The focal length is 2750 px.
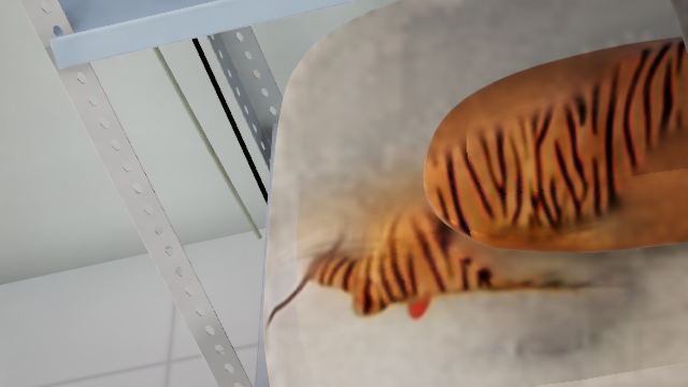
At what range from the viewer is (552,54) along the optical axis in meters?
2.385

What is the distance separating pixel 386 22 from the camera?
2499 mm

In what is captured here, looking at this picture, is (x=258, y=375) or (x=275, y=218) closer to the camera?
(x=275, y=218)

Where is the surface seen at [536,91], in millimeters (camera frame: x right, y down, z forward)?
(156, -82, 2227)

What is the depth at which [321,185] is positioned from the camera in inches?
93.56

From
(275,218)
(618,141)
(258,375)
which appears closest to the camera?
(618,141)

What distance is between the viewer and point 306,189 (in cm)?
238.3

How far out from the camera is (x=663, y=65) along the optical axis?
2188 mm

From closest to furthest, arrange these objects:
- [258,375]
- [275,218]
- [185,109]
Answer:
[275,218] → [258,375] → [185,109]

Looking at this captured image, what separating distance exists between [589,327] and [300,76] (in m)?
0.433

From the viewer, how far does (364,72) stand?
2.456 metres

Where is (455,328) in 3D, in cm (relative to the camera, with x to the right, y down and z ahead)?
(9.1, 11.0, 224.4)

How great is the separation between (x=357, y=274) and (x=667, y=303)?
0.866 ft

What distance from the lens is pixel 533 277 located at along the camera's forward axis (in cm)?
224.2

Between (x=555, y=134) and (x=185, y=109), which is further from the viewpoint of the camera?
(x=185, y=109)

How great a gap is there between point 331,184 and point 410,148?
74 mm

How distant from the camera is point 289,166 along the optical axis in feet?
7.952

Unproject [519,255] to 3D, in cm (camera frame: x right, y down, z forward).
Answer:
(14.4, 5.1, 225.3)

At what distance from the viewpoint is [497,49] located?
7.917 feet

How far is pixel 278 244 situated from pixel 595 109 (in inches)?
12.99

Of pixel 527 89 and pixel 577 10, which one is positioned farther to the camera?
pixel 577 10

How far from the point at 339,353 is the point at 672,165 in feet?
1.086

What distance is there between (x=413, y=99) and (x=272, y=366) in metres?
0.276
